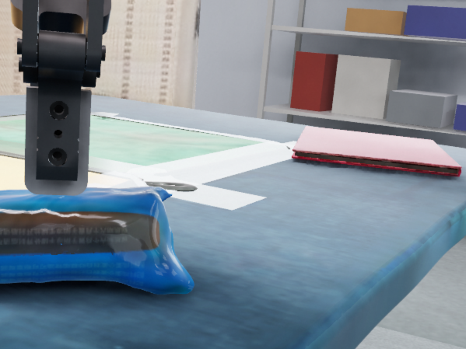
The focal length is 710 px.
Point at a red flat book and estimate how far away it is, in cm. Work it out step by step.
Location: (346, 142)
Endpoints: (297, 141), (453, 159)
Apparent span = sqrt((453 - 297)^2 + (159 - 141)^2) = 157 px
Physical span ≈ 15.7 cm
Depth = focal length * physical span / apparent span = 710 * 15.7 / 157 = 71.0 cm
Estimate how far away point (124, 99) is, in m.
1.164
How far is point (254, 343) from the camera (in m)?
0.263
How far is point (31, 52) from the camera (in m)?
0.217
